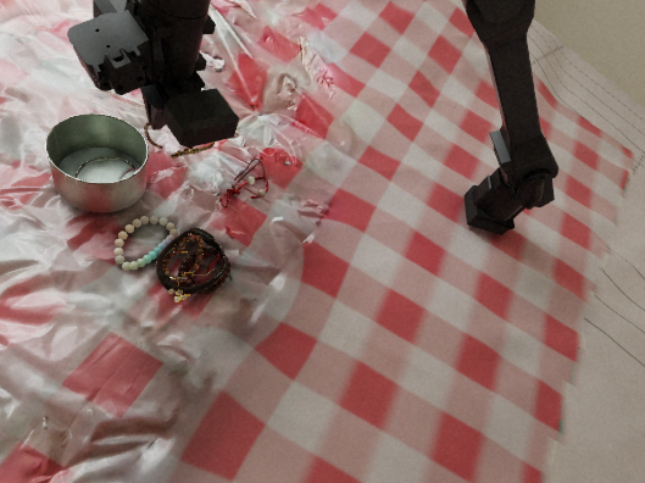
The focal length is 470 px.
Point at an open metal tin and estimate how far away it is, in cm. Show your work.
Location: (111, 195)
Edge pixels: (96, 113), (96, 212)
Span in pixels = 212 - 113 = 99 px
True span ~ 11.2 cm
Distance from the camera = focal length * true span / span in pixels = 470 * 11.2 / 99 = 53.2 cm
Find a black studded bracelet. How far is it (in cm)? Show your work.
Location: (195, 232)
Edge pixels: (162, 285), (218, 242)
Span in pixels = sqrt((218 - 162)**2 + (285 - 242)**2) = 71 px
True span ~ 7.9 cm
Distance from the camera = focal length * true span / span in pixels = 470 * 7.9 / 71 = 52.3 cm
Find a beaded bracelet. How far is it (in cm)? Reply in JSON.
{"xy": [174, 232], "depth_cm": 52.4}
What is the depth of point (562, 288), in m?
0.693
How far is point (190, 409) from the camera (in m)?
0.442
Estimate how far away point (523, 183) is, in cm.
59.3
